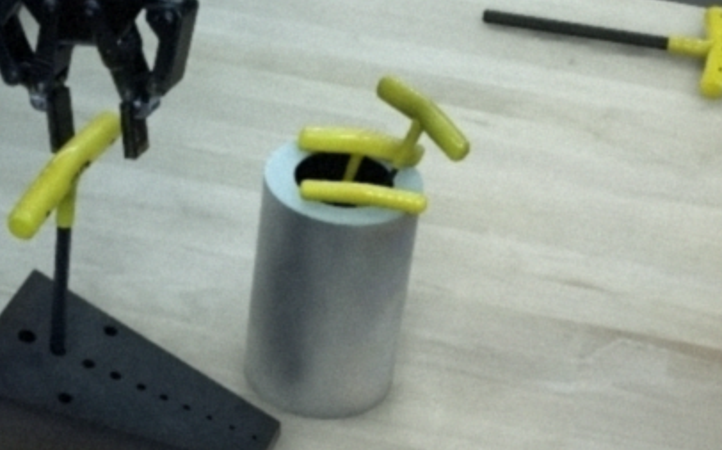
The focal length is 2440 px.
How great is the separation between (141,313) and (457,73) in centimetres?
42.4

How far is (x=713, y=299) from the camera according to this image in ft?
5.73

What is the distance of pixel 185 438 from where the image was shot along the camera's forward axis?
4.986 ft

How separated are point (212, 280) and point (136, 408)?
0.19 metres

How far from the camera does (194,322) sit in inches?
65.13

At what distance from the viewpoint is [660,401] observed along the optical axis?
64.71 inches

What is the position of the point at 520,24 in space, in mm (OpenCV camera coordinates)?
(132, -167, 2027)

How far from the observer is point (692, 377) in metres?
1.67

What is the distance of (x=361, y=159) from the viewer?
1556 mm

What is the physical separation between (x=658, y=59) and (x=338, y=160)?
20.87 inches

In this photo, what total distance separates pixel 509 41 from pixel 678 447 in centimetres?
51.3

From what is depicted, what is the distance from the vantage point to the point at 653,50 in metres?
2.03

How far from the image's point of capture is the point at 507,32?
2026mm

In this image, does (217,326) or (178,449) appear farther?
(217,326)

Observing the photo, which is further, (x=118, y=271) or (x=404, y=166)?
(x=118, y=271)

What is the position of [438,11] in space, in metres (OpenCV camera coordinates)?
(0.065, -0.179, 2.042)

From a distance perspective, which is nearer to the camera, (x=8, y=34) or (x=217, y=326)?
(x=8, y=34)
